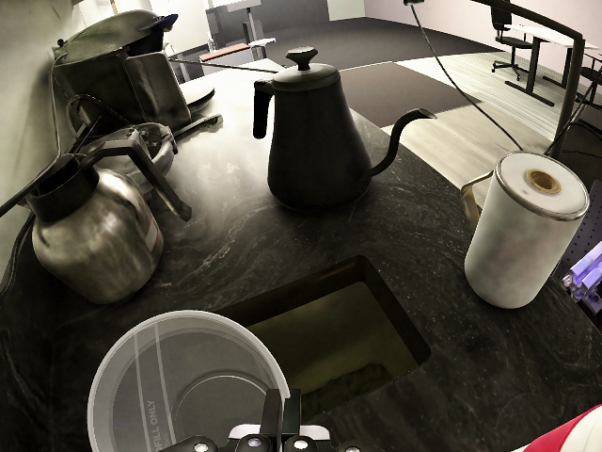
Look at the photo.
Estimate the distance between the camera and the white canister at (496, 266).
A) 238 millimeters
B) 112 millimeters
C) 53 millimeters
A
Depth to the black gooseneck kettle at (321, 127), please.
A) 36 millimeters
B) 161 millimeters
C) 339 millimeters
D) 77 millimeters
C
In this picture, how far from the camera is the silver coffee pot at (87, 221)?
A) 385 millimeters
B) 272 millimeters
B
